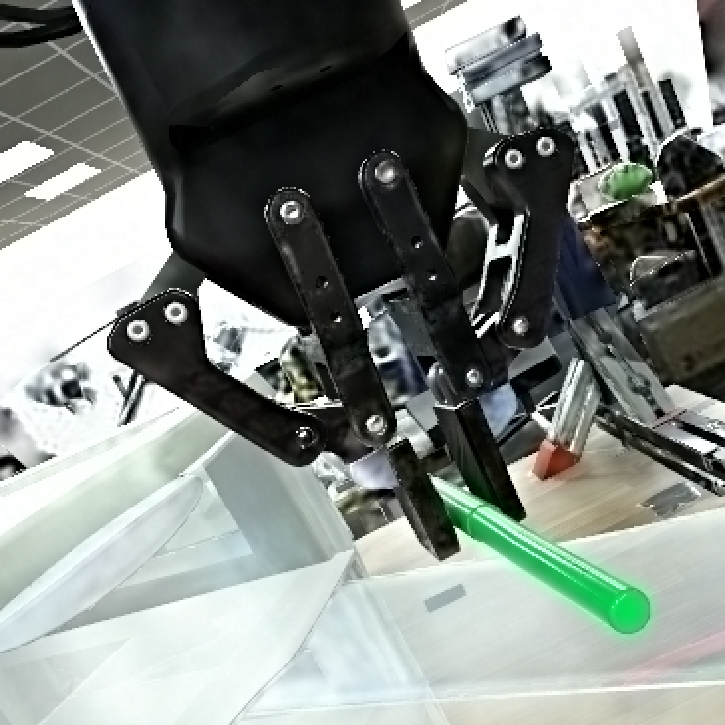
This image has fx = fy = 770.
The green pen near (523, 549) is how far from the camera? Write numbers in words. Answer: seventeen centimetres
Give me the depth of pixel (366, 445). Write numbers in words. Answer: twenty-one centimetres
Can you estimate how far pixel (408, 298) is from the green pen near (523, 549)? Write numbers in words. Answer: seven centimetres
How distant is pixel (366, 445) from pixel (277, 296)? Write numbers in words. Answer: five centimetres
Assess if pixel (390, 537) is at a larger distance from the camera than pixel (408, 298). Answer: yes
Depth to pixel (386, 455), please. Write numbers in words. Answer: twenty-one centimetres
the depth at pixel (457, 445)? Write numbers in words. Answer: twenty-two centimetres
